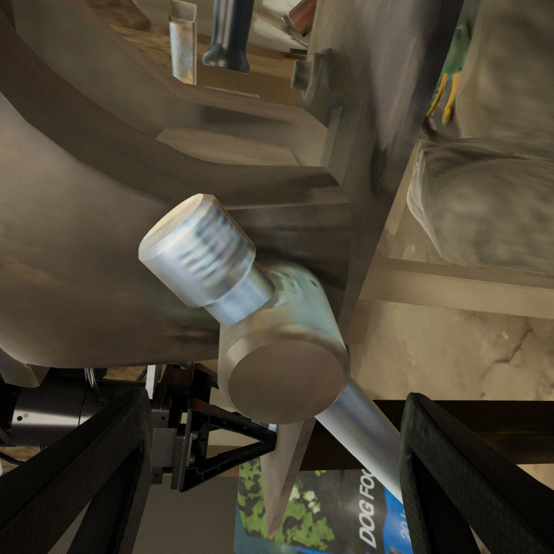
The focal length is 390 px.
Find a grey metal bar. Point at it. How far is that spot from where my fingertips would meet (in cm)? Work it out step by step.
Where the fingertips would meet: at (273, 413), depth ≈ 9.5 cm
Grey metal bar: at (180, 25), depth ≈ 29.5 cm
Ahead = object depth − fingertip depth = 29.5 − 9.5 = 20.0 cm
Right of the fingertips ≈ -7.3 cm
Down from the fingertips ≈ -22.5 cm
Distance = √(ahead² + right² + down²) = √(20.0² + (-7.3)² + (-22.5)²) = 31.0 cm
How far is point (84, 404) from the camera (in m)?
0.31
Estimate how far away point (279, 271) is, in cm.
12.2
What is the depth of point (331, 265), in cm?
13.6
